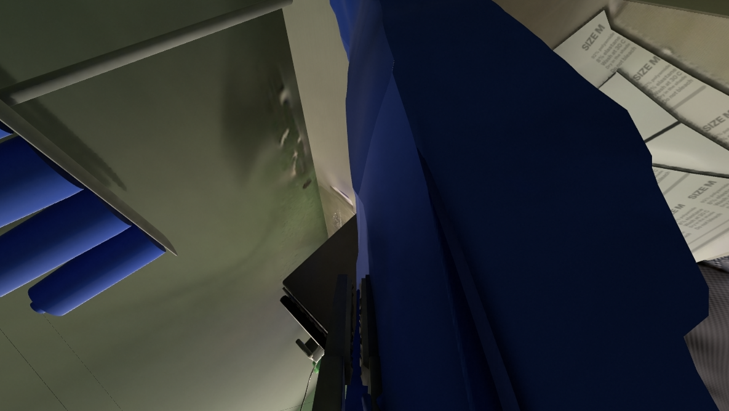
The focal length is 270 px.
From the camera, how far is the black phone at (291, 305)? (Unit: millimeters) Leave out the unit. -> 294
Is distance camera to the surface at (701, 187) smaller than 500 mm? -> yes
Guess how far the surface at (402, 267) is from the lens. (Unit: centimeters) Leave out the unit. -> 7.4
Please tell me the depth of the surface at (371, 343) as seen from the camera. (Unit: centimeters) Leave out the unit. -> 9.7
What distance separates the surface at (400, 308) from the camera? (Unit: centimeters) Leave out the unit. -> 7.3
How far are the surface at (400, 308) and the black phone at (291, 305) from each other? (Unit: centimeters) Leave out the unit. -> 25.3
